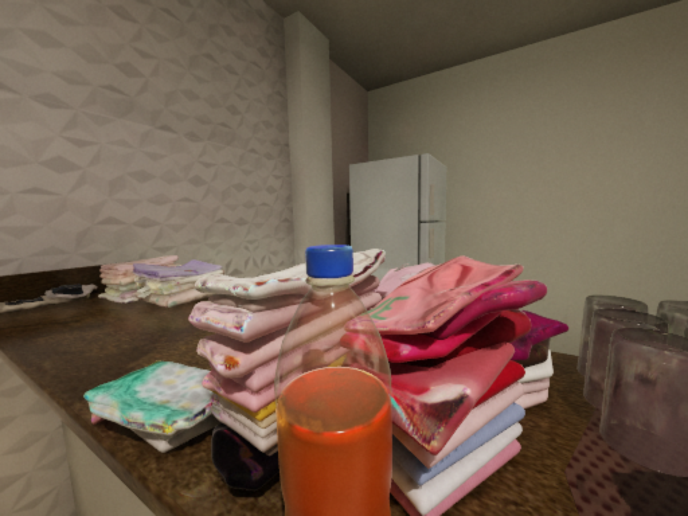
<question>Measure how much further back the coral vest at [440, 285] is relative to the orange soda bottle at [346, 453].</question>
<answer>0.113 m</answer>
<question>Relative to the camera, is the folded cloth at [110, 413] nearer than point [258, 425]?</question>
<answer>no</answer>
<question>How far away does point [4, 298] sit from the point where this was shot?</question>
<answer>0.907 m</answer>
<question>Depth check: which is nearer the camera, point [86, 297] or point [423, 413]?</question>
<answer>point [423, 413]</answer>
